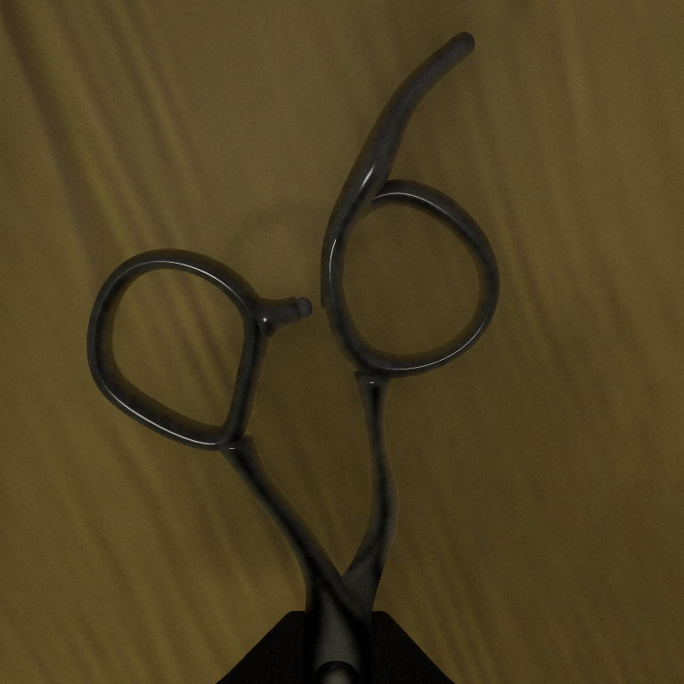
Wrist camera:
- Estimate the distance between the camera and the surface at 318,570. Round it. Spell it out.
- nine centimetres
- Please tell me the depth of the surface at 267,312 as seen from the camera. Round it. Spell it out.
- eight centimetres
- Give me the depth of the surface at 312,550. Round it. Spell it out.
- nine centimetres
